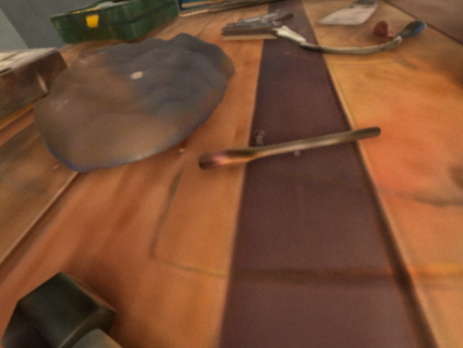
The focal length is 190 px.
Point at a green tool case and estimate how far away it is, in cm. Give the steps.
Location: (81, 27)
Edge pixels: (57, 31), (177, 8)
Span in the image = √((177 − 57)² + (31 − 8)²) = 122 px
Actual span ≈ 20.9 cm
Distance from the camera = focal length × actual span ÷ span in the image = 190 × 20.9 ÷ 122 = 32.5 cm
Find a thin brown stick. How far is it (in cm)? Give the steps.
Location: (239, 157)
Edge pixels: (198, 162), (380, 130)
Span in the image = √((380 − 198)² + (162 − 130)²) = 185 px
Actual span ≈ 8.5 cm
Distance from the camera = focal length × actual span ÷ span in the image = 190 × 8.5 ÷ 185 = 8.7 cm
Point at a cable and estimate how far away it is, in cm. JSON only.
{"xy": [416, 29], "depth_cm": 14.4}
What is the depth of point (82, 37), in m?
0.318
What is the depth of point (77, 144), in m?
0.097
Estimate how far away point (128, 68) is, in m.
0.126
